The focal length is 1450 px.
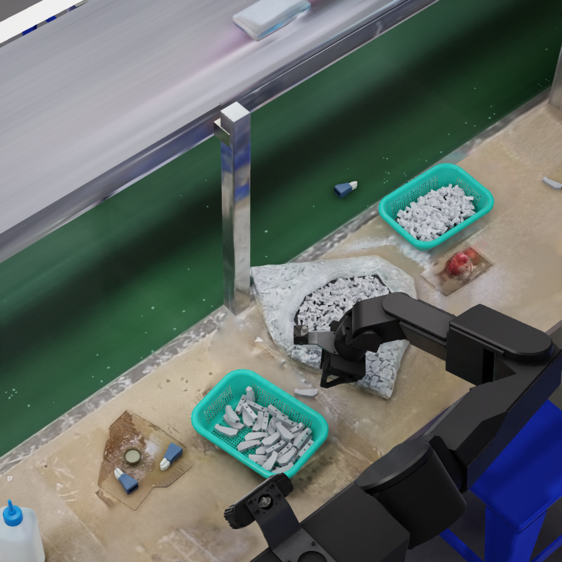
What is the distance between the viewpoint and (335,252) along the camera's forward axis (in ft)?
9.327

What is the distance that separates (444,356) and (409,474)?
448 mm

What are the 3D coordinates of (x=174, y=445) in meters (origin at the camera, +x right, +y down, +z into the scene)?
(-0.185, 0.286, 2.531)

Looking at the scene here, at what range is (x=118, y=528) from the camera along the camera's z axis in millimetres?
2448

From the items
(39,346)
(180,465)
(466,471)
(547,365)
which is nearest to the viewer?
(466,471)

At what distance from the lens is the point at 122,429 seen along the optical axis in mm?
2569

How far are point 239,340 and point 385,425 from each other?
32.1cm

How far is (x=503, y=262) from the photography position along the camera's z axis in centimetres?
283.8

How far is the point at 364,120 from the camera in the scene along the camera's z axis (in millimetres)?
3091

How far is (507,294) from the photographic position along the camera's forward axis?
2.787 m

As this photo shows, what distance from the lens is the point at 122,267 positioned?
2.821m

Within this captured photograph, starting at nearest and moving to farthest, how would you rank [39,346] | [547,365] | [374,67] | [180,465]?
[547,365] → [180,465] → [39,346] → [374,67]

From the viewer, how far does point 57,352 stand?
2689mm

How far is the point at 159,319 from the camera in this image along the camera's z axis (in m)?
2.743

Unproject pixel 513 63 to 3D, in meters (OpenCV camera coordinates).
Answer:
(0.515, -0.481, 3.215)

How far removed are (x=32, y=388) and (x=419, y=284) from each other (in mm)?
758

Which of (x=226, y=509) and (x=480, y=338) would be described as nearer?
(x=226, y=509)

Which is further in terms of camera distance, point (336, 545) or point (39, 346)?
point (39, 346)

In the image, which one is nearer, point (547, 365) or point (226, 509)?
point (226, 509)

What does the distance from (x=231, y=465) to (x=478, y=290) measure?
2.012 feet

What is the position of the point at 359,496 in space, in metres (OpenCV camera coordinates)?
(0.105, 0.289, 1.945)

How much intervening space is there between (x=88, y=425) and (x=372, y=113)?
3.189 feet

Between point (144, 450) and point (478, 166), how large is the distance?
953mm
